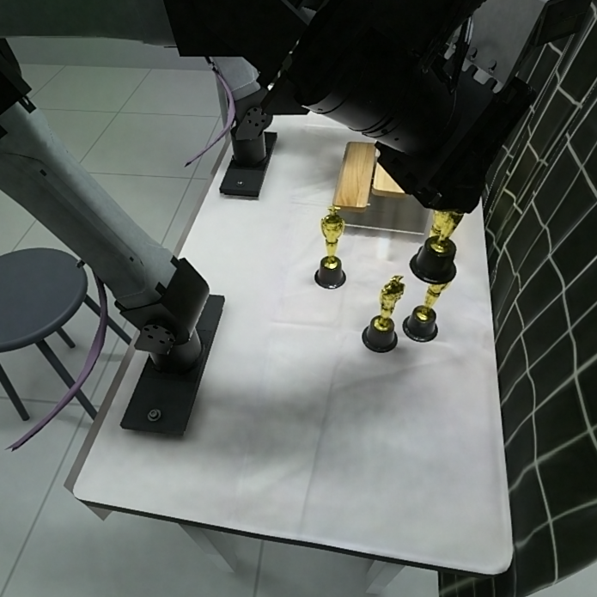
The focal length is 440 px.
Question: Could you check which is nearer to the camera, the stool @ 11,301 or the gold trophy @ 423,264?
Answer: the gold trophy

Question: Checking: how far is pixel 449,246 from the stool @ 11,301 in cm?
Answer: 102.0 centimetres

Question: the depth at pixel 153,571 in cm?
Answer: 107.1 centimetres

